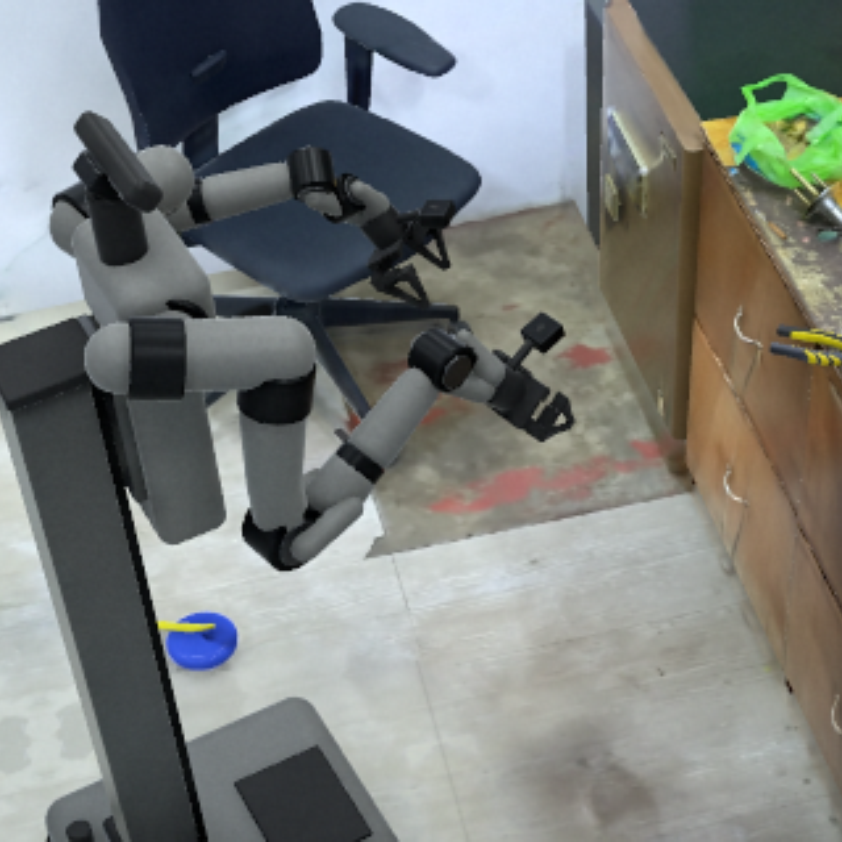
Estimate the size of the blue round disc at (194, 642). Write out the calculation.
Actual size ≈ 12.5 cm
Endpoints: (168, 649), (236, 632)
Size in pixels = √((236 − 168)² + (649 − 632)²) = 70 px
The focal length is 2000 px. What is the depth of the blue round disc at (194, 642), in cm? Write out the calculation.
Depth = focal length × actual size ÷ size in pixels = 2000 × 12.5 ÷ 70 = 357.1 cm
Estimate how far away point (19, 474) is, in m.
2.484
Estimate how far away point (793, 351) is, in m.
2.843
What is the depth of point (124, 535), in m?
2.535
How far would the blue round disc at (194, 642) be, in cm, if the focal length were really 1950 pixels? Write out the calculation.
Depth = focal length × actual size ÷ size in pixels = 1950 × 12.5 ÷ 70 = 348.2 cm
